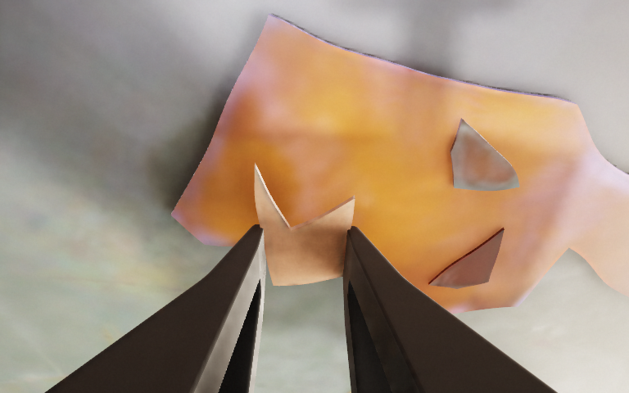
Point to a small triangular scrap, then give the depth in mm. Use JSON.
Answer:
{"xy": [481, 167], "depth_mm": 120}

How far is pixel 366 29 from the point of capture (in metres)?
0.102

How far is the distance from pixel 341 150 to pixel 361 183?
1.3 centimetres

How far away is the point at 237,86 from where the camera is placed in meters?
0.106

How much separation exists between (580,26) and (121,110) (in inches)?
4.62

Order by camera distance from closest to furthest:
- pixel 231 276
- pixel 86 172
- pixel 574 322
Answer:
pixel 231 276 < pixel 86 172 < pixel 574 322

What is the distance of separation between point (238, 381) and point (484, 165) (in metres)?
0.086

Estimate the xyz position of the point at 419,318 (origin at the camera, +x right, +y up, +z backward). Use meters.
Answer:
(0.017, -0.019, -0.067)

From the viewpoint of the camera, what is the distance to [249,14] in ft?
0.326

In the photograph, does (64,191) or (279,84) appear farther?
(64,191)

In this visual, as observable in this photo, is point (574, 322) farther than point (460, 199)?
Yes

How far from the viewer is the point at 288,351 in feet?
0.579

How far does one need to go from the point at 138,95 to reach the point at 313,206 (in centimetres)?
5.7

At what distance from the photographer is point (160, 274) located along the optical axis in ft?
0.489

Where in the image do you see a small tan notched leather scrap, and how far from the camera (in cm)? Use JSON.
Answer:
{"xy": [292, 252], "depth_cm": 11.3}

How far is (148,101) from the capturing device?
11.1cm

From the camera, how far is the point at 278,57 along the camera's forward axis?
0.102 metres

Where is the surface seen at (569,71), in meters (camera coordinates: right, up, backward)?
(0.065, 0.032, -0.109)

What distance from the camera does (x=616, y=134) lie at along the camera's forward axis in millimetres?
119
